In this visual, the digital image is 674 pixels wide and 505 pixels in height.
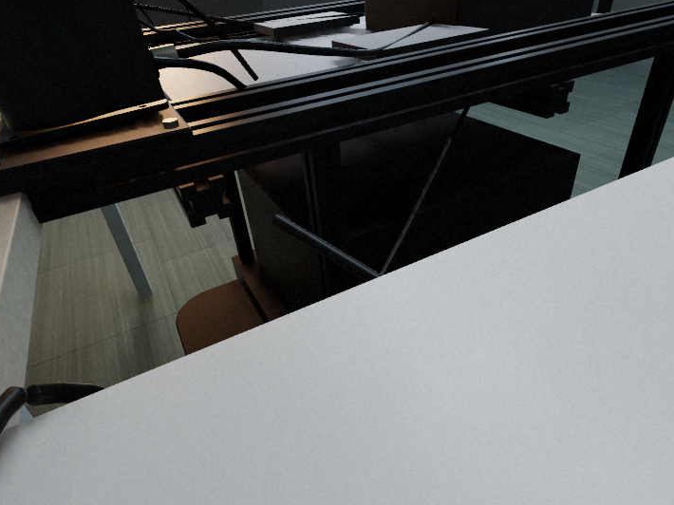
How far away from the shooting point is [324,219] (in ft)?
1.486

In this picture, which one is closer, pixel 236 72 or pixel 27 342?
pixel 27 342

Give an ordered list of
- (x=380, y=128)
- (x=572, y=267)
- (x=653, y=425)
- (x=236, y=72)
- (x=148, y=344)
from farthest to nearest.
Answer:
1. (x=148, y=344)
2. (x=236, y=72)
3. (x=380, y=128)
4. (x=572, y=267)
5. (x=653, y=425)

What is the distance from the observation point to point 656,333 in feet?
0.417

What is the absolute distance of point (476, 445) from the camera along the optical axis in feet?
0.341

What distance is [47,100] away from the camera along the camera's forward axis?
24.2cm

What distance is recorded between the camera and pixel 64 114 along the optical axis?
9.78 inches

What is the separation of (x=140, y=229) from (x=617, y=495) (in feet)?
6.119

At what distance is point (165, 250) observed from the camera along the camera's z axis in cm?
160.2

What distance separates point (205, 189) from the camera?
0.289 meters

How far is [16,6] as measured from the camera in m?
0.219

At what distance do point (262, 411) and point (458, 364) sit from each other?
0.184ft

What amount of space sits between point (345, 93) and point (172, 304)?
1.167 metres

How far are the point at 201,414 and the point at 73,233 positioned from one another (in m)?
1.948

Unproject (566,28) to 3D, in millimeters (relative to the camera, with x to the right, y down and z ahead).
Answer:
(252, -245, 474)

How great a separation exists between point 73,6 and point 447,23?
46.4 cm

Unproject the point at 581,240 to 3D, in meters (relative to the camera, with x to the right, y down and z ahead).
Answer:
(0.095, -0.005, 0.168)

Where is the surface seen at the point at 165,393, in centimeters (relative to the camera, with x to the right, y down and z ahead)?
(-4.9, 4.0, 12.5)

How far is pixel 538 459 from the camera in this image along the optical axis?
0.100 m

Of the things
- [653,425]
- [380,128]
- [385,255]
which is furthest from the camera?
[385,255]

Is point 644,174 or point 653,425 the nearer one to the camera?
point 653,425

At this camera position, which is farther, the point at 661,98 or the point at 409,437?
the point at 661,98

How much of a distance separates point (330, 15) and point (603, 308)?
0.746m
